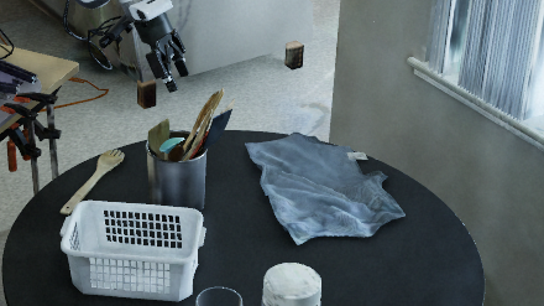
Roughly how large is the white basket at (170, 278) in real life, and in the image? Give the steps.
Physical span ~ 28.3 cm
Edge pixels: (60, 244), (197, 256)
Apparent span = sqrt((197 - 60)**2 + (256 - 244)**2) = 138 px
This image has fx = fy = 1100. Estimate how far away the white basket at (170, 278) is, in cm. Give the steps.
Depth = focal length * physical span / apparent span = 1100 * 28.3 / 138 = 225.6 cm
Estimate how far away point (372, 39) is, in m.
3.196
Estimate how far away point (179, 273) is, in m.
2.245
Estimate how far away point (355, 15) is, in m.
3.240
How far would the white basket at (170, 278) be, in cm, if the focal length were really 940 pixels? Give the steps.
Depth = focal length * physical span / apparent span = 940 * 28.3 / 138 = 192.8 cm
